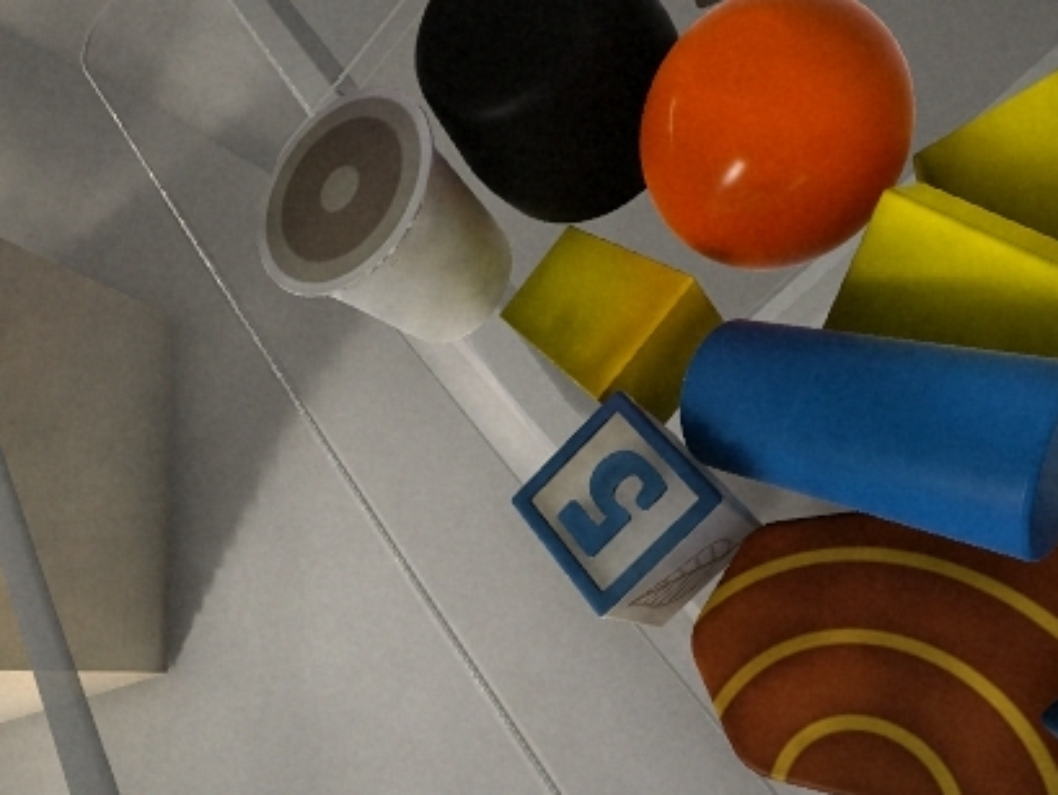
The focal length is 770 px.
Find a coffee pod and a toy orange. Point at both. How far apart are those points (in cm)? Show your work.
Coffee pod: pixel (345, 167), depth ≈ 17.0 cm
Toy orange: pixel (774, 151), depth ≈ 12.8 cm
Difference across the image ≈ 8.5 cm
Depth difference = 17.0 − 12.8 = 4.2 cm
Total distance = √(difference across the image² + depth difference²) = √(8.5² + 4.2²) = 9.5 cm
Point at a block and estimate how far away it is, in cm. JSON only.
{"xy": [668, 537], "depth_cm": 13.0}
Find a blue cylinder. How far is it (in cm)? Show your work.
Location: (795, 397)
Opposite edges: (877, 517), (900, 339)
Size in pixels = √((900 − 877)² + (517 − 339)²) = 179 px
Physical size ≈ 2.8 cm
Distance = focal length × physical size ÷ size in pixels = 770 × 2.8 ÷ 179 = 12.0 cm
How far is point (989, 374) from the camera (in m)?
0.11
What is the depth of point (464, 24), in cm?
16.5
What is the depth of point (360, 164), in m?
0.17
